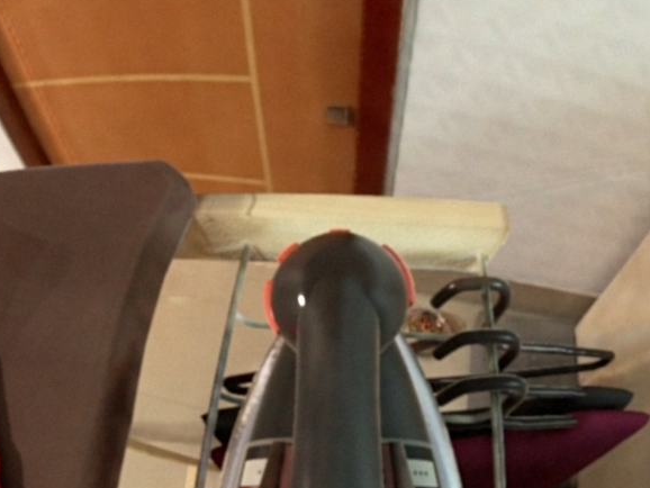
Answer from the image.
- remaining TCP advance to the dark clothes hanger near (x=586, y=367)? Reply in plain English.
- 274 millimeters from the fingertips.
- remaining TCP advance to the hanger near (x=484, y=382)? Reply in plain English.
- 101 millimeters from the fingertips.
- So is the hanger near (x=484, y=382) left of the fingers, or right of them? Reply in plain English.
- Right, as far as I can tell.
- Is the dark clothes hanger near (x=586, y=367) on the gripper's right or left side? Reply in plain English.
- Right, that's it.
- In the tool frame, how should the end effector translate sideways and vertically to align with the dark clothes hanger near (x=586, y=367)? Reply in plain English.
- The gripper should go 255 millimeters to the right and 132 millimeters down.
